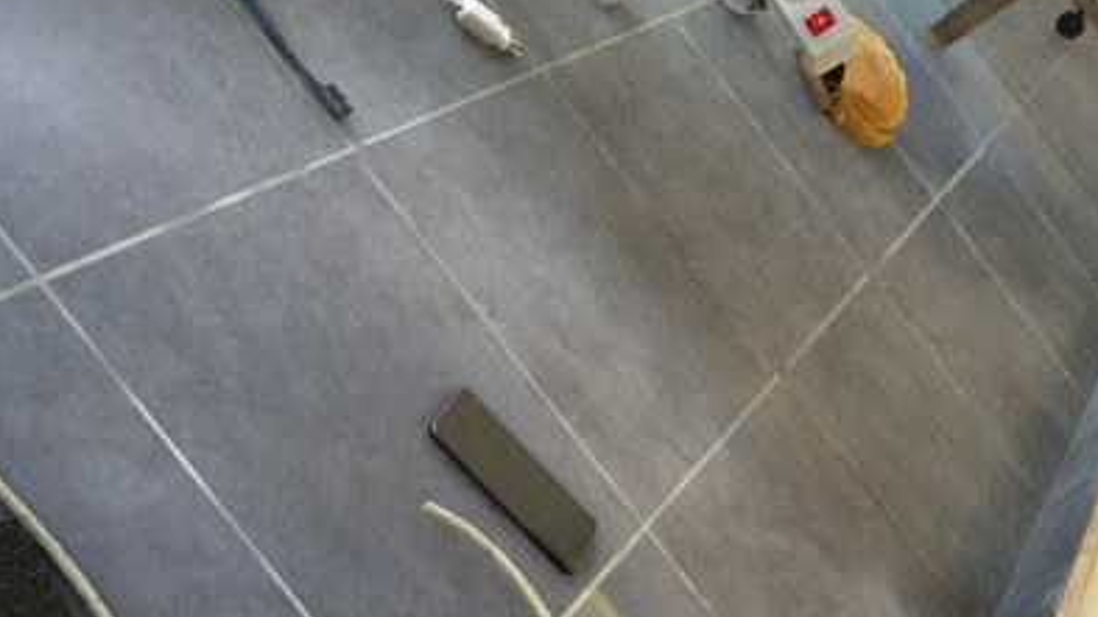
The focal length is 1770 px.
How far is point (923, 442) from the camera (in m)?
2.040
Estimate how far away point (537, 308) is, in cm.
156.3
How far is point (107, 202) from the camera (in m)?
1.215
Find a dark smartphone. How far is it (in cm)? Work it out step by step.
Pixel: (456, 422)
Opposite edges: (443, 407), (583, 552)
Size in the image = √((583 − 443)² + (552 − 407)²) = 202 px
True size ≈ 16.0 cm
Depth = focal length × true size / size in the image = 1770 × 16.0 / 202 = 140.2 cm
